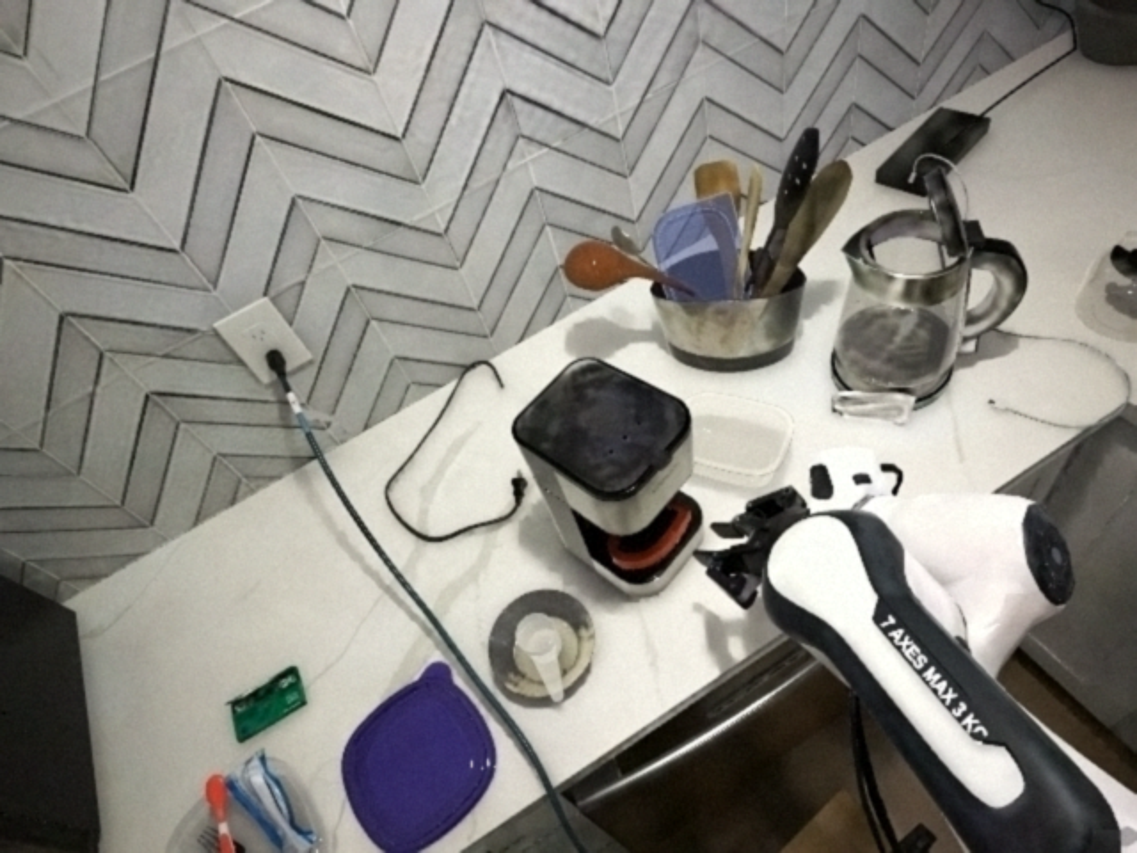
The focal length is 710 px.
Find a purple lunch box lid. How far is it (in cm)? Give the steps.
Pixel: (391, 754)
Opposite edges: (374, 709), (462, 819)
Span in the image = √((462 − 374)² + (819 − 709)²) = 141 px
Physical span ≈ 17.2 cm
Distance from the camera = focal length × physical span ÷ span in the image = 710 × 17.2 ÷ 141 = 86.6 cm
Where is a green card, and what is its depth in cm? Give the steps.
Pixel: (276, 695)
Opposite edges: (232, 723), (301, 684)
Span in the image = √((301 − 232)² + (723 − 684)²) = 79 px
Physical span ≈ 9.6 cm
Distance from the camera = focal length × physical span ÷ span in the image = 710 × 9.6 ÷ 79 = 86.3 cm
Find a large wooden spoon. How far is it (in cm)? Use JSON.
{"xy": [835, 191], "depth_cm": 88.0}
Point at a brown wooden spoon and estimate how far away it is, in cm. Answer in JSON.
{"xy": [599, 258], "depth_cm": 94.6}
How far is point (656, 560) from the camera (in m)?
0.844
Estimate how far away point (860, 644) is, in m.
0.408
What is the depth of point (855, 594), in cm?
42.7
